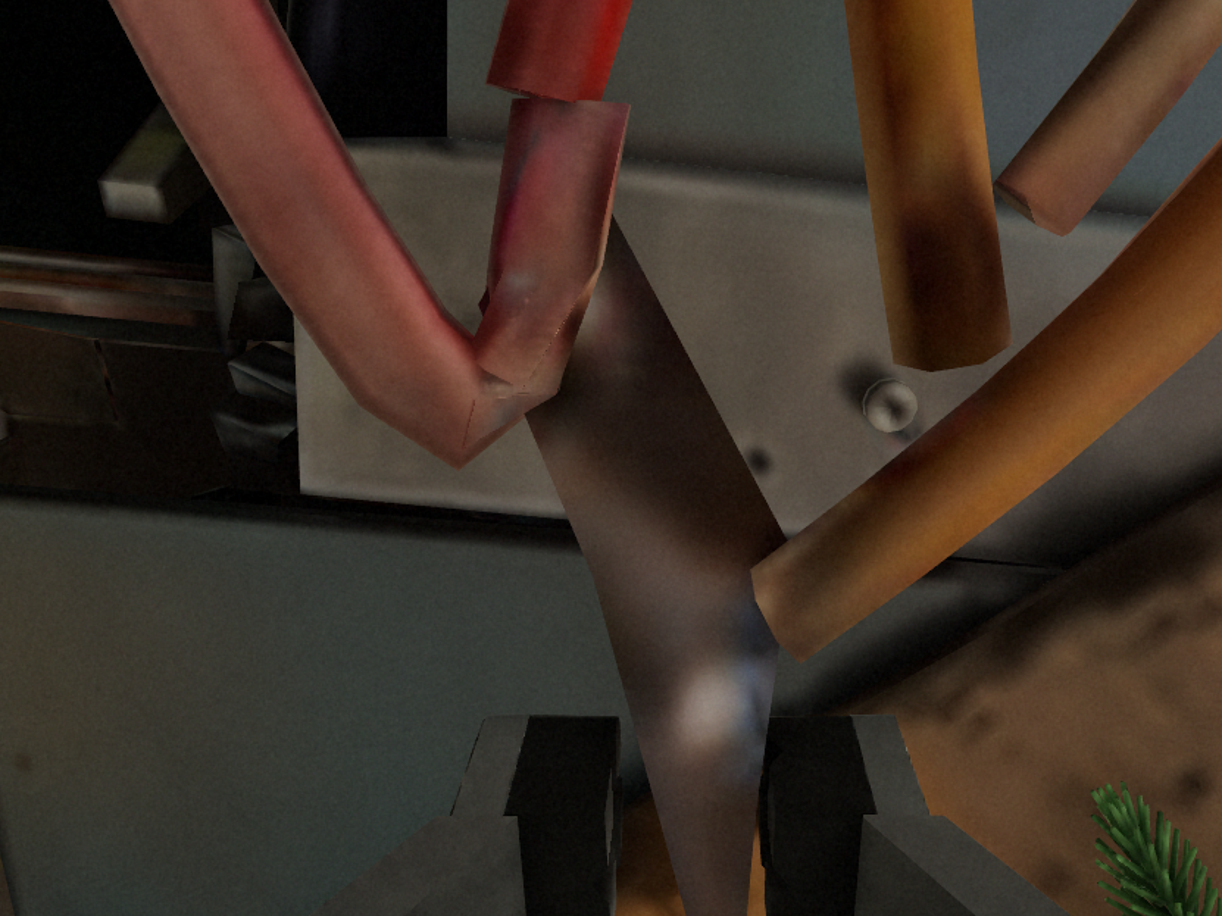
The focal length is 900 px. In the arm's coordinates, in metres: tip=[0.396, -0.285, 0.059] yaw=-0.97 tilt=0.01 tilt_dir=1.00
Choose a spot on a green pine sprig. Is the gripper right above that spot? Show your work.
Green pine sprig: at (1141, 874)
Spot straight below the gripper: (692, 503)
Offset right in the picture ≈ 0.088 m
Offset up in the picture ≈ -0.069 m
Picture right, in the arm's axes = (cos(yaw), sin(yaw)) = (cos(-0.97), sin(-0.97)) = (0.565, -0.825)
Picture up, in the arm's axes = (-sin(yaw), cos(yaw)) = (0.825, 0.565)
Move = offset right × picture right + offset up × picture up = 0.088 × (0.565, -0.825) + (-0.069) × (0.825, 0.565) = (-0.007, -0.112) m
New position = tip + move = (0.396, -0.285) + (-0.007, -0.112) = (0.389, -0.397) m
Length of the move = √((-0.007)² + (-0.112)²) = 0.112 m
Lined up (within 0.02 m)? 0.112 ≥ 0.02, so no
